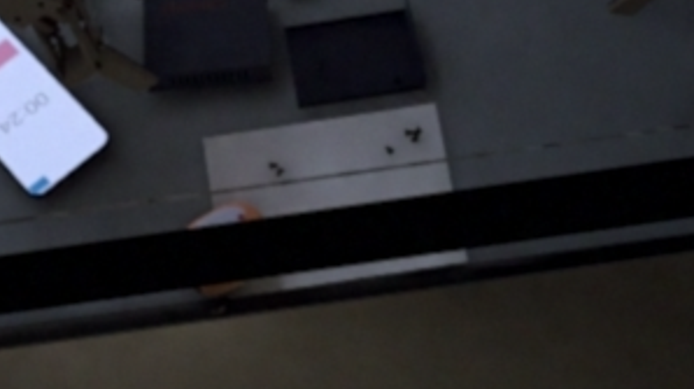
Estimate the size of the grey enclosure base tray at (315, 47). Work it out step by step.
Physical size ≈ 9.8 cm
Opposite edges: (291, 65), (418, 42)
Size in pixels = √((418 - 291)² + (65 - 42)²) = 129 px
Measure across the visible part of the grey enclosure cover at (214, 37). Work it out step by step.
Physical size ≈ 9.5 cm
Opposite edges: (144, 44), (269, 33)
Size in pixels = √((269 - 144)² + (44 - 33)²) = 125 px
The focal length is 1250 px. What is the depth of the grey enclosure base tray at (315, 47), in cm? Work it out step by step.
Distance = focal length · physical size / size in pixels = 1250 · 9.8 / 129 = 95.0 cm
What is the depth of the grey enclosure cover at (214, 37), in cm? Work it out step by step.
Distance = focal length · physical size / size in pixels = 1250 · 9.5 / 125 = 95.0 cm
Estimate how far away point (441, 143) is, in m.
0.897
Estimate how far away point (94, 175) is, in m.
0.918
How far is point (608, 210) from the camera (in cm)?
66.7
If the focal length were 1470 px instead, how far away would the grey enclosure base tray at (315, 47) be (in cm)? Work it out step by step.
Distance = focal length · physical size / size in pixels = 1470 · 9.8 / 129 = 111.7 cm
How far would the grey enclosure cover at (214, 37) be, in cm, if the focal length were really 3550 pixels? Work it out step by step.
Distance = focal length · physical size / size in pixels = 3550 · 9.5 / 125 = 269.8 cm
